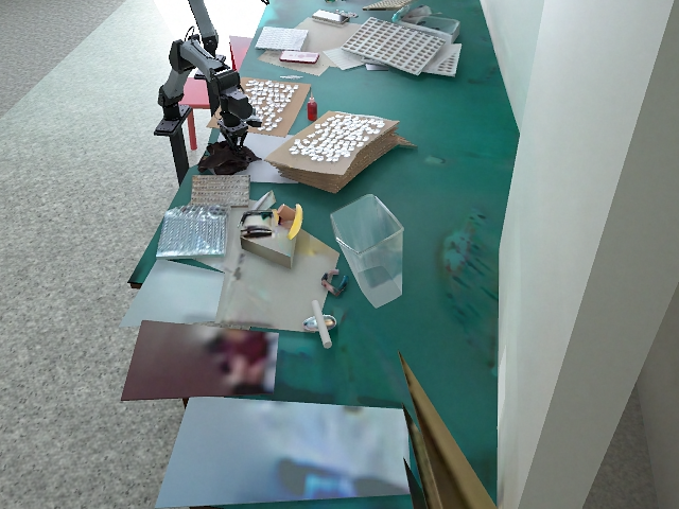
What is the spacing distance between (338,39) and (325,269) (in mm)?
1538

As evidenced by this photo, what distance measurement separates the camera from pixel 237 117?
2.280 m

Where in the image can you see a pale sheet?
(179,293)

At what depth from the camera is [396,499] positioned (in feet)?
4.851

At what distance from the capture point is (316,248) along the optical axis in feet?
6.887

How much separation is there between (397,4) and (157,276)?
192.9cm

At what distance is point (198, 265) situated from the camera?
2.051 meters

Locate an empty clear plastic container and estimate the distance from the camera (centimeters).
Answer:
[364, 239], 207.6 centimeters

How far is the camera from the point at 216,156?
2.401m

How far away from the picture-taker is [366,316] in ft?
6.188

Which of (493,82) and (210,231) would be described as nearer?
(210,231)

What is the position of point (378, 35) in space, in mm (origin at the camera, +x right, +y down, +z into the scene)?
(171, -969, 3067)

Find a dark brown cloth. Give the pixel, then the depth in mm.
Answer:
(231, 160), 2401 mm

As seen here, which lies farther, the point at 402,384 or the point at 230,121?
the point at 230,121

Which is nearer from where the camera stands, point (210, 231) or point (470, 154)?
point (210, 231)

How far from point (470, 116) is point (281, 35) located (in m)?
1.022

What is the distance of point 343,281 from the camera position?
196.9 centimetres

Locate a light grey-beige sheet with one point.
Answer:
(256,281)

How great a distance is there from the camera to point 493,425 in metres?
1.617

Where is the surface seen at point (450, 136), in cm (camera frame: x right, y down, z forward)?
(41.3, -44.1, 258.3)

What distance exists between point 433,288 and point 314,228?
442 millimetres
